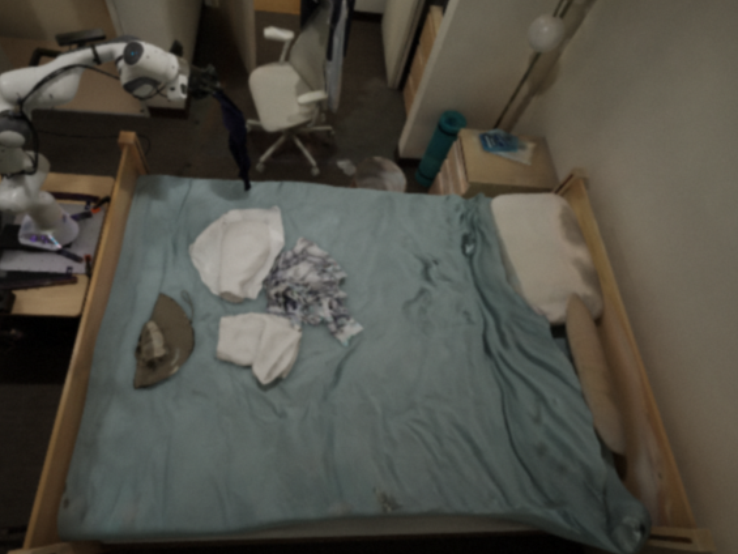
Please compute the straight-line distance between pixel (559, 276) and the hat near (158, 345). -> 1.68 m
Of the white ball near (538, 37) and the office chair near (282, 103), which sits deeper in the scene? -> The office chair
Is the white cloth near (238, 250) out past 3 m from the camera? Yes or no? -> No
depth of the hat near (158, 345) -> 1.62 m
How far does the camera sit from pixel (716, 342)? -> 1.68 m
